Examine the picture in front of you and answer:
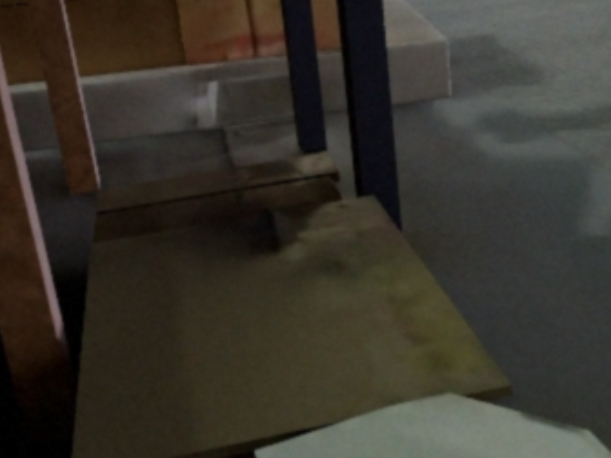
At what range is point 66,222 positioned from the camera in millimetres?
1840

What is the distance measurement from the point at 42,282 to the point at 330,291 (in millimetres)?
329

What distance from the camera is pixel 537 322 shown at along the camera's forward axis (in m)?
1.283

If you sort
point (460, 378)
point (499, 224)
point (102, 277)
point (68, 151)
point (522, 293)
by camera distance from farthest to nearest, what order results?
1. point (68, 151)
2. point (499, 224)
3. point (522, 293)
4. point (102, 277)
5. point (460, 378)

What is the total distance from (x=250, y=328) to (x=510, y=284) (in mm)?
486

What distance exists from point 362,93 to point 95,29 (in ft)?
3.612

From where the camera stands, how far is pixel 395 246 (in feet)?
4.028

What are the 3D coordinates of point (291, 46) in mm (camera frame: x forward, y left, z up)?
(1963, 28, 381)

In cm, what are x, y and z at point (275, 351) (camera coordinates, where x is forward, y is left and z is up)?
(101.7, 3.2, -13.0)

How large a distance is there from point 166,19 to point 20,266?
4.290ft

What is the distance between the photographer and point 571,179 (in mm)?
1748

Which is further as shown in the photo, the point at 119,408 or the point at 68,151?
the point at 68,151

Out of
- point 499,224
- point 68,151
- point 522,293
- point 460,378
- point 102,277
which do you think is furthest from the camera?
point 68,151

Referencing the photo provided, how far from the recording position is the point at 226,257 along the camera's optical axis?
125.8cm

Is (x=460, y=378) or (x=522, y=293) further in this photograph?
(x=522, y=293)

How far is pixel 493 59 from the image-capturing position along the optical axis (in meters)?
2.655

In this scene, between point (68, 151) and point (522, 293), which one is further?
point (68, 151)

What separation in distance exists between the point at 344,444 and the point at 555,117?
1.430 m

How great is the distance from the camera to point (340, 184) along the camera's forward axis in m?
1.861

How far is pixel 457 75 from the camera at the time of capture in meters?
2.532

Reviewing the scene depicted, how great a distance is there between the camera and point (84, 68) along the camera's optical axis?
7.560ft

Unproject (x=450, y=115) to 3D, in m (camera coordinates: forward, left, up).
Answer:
(2.203, -0.339, 0.266)

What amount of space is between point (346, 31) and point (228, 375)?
58.1 cm
